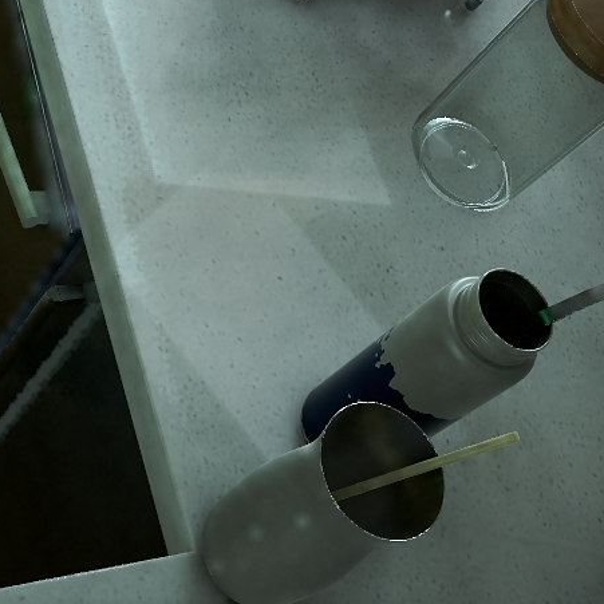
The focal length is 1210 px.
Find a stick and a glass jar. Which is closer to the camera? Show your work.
Stick: pixel (498, 441), depth ≈ 66.0 cm
Glass jar: pixel (556, 98), depth ≈ 90.8 cm
Depths: 66.0 < 90.8
Answer: stick
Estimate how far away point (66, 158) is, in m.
0.92
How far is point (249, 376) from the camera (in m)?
0.86
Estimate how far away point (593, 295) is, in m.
0.70
